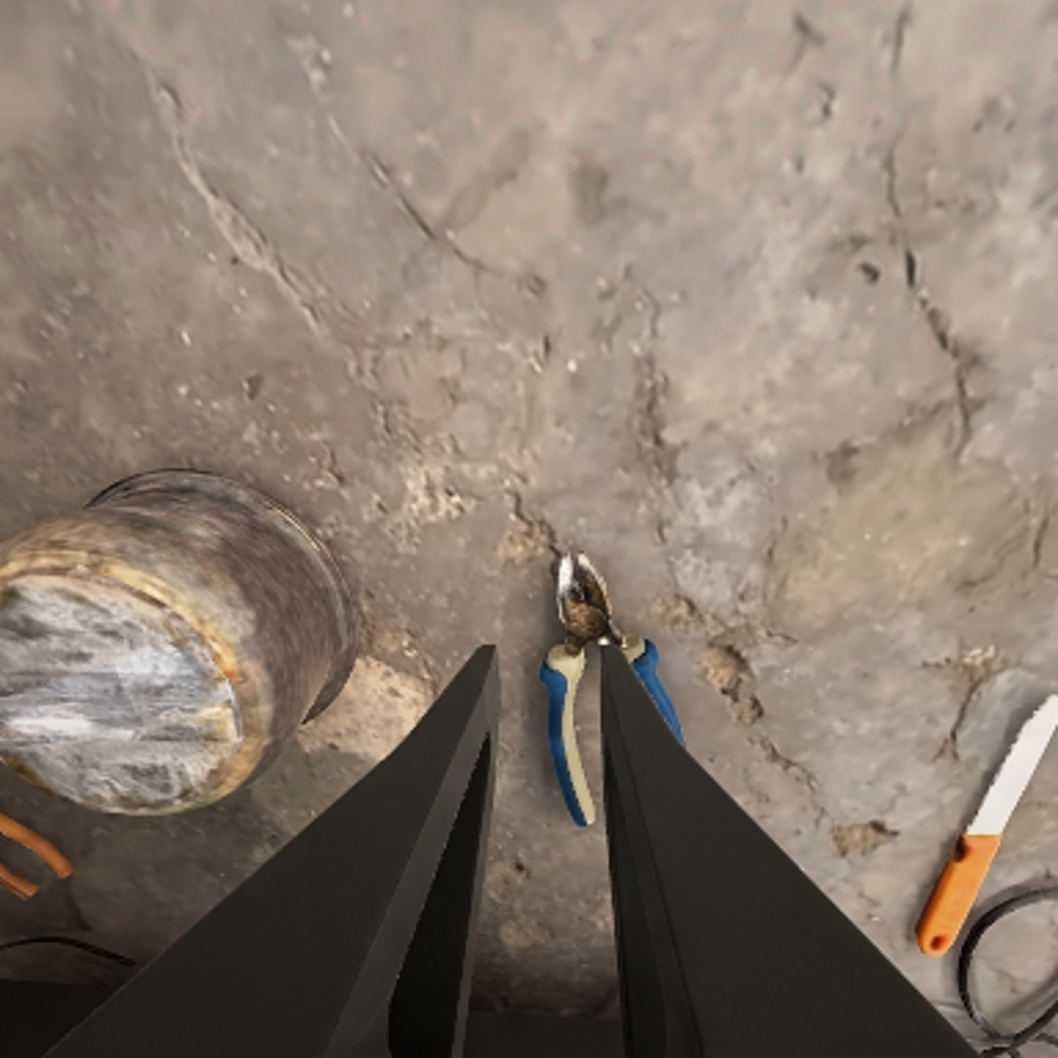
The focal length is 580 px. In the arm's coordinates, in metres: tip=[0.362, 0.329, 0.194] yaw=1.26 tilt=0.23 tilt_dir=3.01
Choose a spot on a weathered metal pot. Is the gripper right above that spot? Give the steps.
Weathered metal pot: pixel (17, 613)
Where the gripper would land: (578, 450)
Gap right in the image ≈ -0.224 m
Gap up in the image ≈ -0.050 m
Image right, in the arm's axes = (cos(yaw), sin(yaw)) = (cos(1.26), sin(1.26)) = (0.306, 0.952)
Image up, in the arm's axes = (-sin(yaw), cos(yaw)) = (-0.952, 0.306)
Move = gap right × image right + gap up × image up = -0.224 × (0.306, 0.952) + (-0.050) × (-0.952, 0.306) = (-0.021, -0.229) m
Goal = tip + move = (0.362, 0.329) + (-0.021, -0.229) = (0.341, 0.100) m
Distance to move = √((-0.021)² + (-0.229)²) = 0.230 m
Lined up (within 0.02 m)? 0.230 ≥ 0.02, so no
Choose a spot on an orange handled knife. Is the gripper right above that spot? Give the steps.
Orange handled knife: pixel (962, 883)
Where the gripper would land: (578, 450)
Gap right in the image ≈ 0.242 m
Gap up in the image ≈ -0.270 m
Image right, in the arm's axes = (cos(yaw), sin(yaw)) = (cos(1.26), sin(1.26)) = (0.306, 0.952)
Image up, in the arm's axes = (-sin(yaw), cos(yaw)) = (-0.952, 0.306)
Move = gap right × image right + gap up × image up = 0.242 × (0.306, 0.952) + (-0.270) × (-0.952, 0.306) = (0.331, 0.148) m
Goal = tip + move = (0.362, 0.329) + (0.331, 0.148) = (0.693, 0.477) m
Distance to move = √(0.331² + 0.148²) = 0.363 m
Lined up (within 0.02 m)? 0.363 ≥ 0.02, so no
